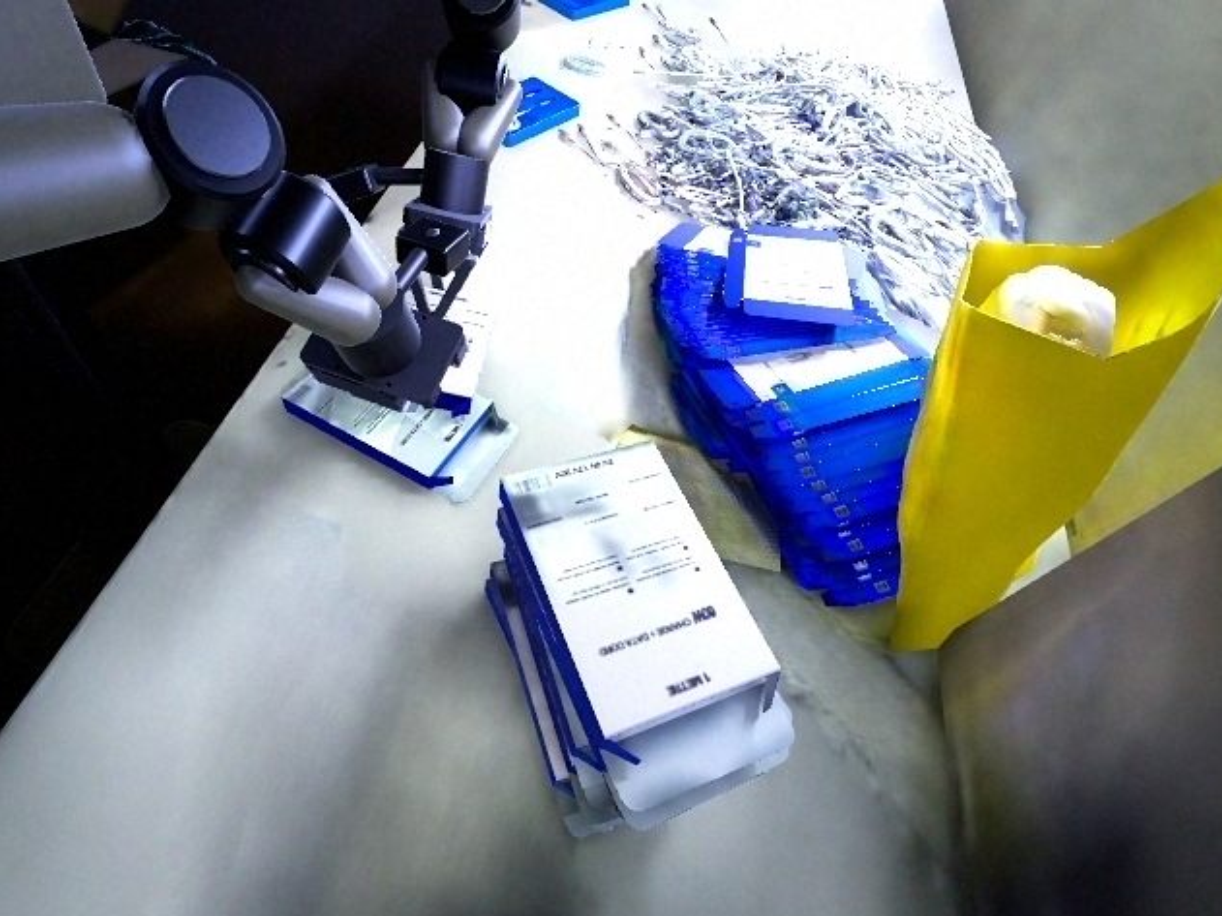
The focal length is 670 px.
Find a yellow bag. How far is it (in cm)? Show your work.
Location: (988, 479)
Opposite edges: (941, 336), (1121, 455)
Apparent span = sqrt((1121 - 941)^2 + (455 - 336)^2) = 216 px
Physical span ≈ 13.6 cm
Distance from the camera = focal length * physical span / apparent span = 670 * 13.6 / 216 = 42.2 cm
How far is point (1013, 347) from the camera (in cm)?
38.2
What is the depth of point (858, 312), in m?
0.643
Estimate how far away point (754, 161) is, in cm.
84.5
